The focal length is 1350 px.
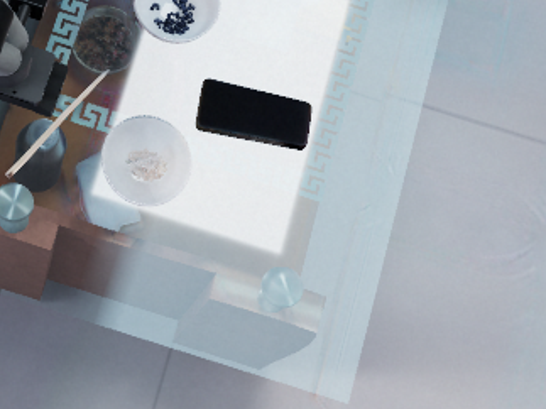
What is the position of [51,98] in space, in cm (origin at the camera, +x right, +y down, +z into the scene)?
(-25.7, -12.3, 155.6)

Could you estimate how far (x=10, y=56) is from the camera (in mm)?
1463

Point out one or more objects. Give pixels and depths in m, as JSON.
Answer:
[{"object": "black phone", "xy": [232, 102], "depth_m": 1.866}]

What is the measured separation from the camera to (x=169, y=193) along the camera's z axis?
1.80 meters

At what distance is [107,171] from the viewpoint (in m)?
1.78

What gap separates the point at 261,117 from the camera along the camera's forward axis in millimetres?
1869

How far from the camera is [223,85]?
1.87 metres

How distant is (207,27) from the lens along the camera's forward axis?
185.7 centimetres

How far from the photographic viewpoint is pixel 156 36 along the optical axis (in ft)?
5.98

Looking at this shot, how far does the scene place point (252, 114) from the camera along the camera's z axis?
1.87 m
